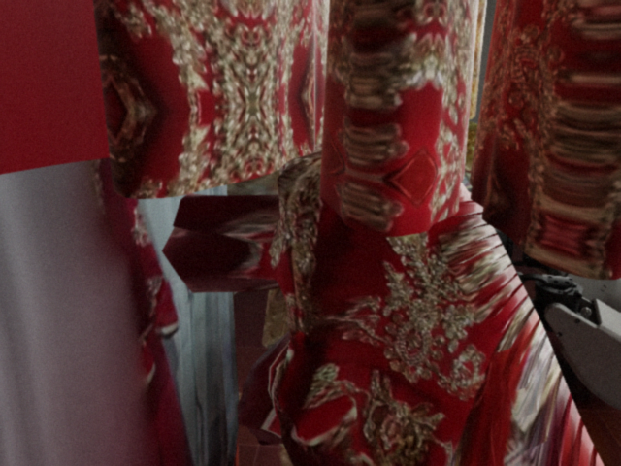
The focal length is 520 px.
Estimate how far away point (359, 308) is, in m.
0.653
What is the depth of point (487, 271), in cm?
59.3
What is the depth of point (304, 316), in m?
0.666
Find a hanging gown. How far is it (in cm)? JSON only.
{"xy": [375, 93], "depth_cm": 32.2}
